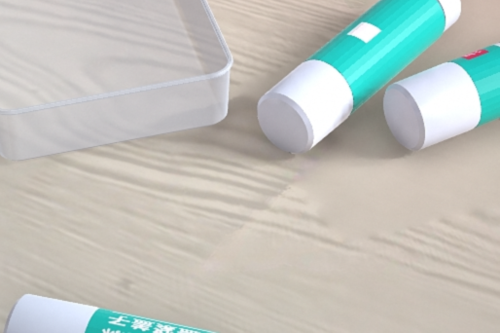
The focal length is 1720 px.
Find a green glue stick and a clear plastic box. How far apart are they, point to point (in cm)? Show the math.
Green glue stick: at (472, 80), depth ≈ 59.6 cm
Clear plastic box: at (57, 66), depth ≈ 64.9 cm
Offset across the image ≈ 14.8 cm
Depth offset = 64.9 - 59.6 = 5.3 cm
Total distance = sqrt(offset across the image^2 + depth offset^2) = sqrt(14.8^2 + 5.3^2) = 15.7 cm
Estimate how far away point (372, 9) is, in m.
0.631
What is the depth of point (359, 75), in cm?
60.6
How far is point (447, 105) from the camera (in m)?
0.590
